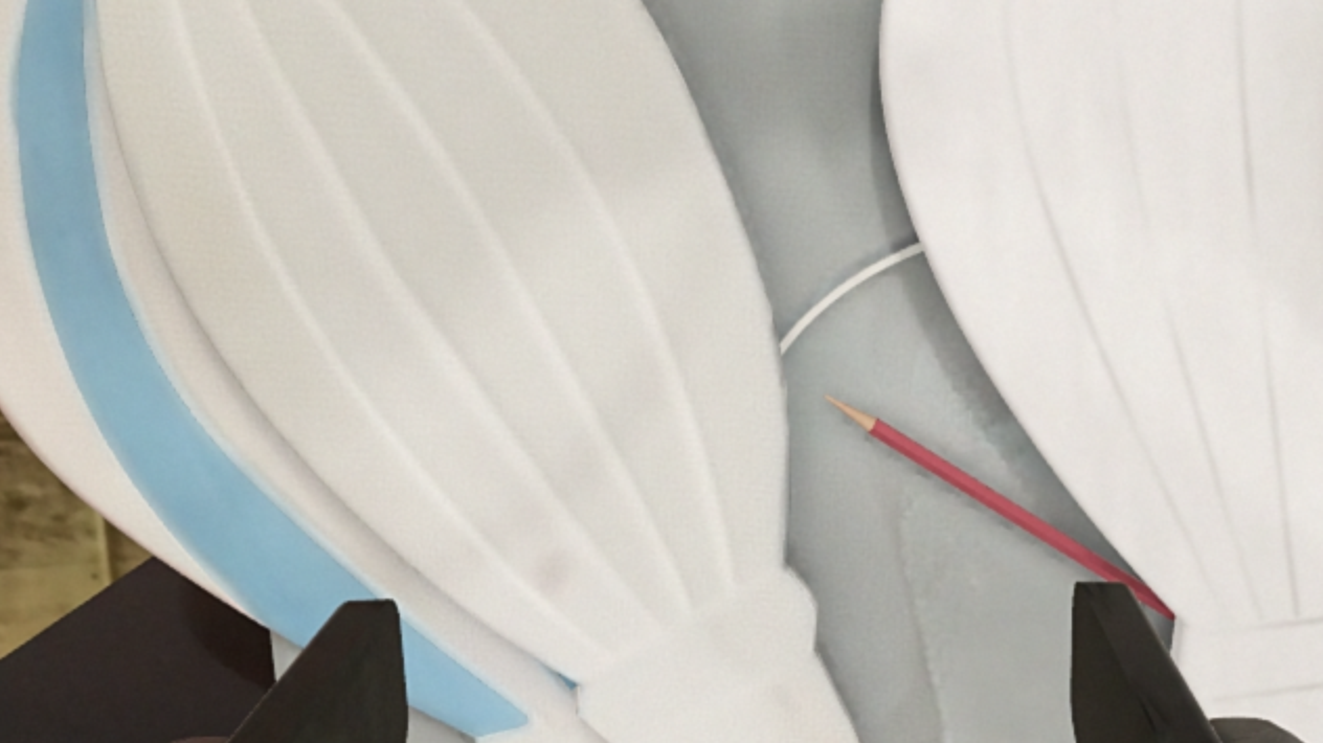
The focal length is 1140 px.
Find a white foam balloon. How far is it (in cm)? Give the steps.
Pixel: (402, 28)
Opposite edges: (274, 427), (734, 197)
Size in pixels = √((734 − 274)² + (427 − 197)²) = 514 px
Real size ≈ 16.3 cm
Distance = focal length × real size / size in pixels = 1140 × 16.3 / 514 = 36.2 cm
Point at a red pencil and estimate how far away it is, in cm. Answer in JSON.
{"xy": [907, 446], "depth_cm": 37.5}
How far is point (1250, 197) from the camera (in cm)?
35.1
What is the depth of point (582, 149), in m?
0.35
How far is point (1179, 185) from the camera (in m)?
0.35
